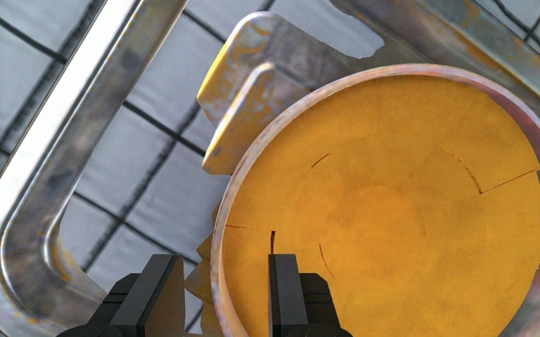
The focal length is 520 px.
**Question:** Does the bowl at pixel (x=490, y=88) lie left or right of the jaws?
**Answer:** Right.

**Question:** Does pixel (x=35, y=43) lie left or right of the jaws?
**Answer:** Left.

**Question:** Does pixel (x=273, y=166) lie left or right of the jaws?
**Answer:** Right.

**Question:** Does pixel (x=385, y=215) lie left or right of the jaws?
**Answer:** Right.

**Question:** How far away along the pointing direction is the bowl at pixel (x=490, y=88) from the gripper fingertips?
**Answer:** 3.5 cm.

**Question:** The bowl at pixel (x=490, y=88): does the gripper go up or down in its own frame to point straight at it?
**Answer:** Up.

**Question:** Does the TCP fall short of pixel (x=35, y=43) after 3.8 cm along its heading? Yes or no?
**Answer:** Yes.

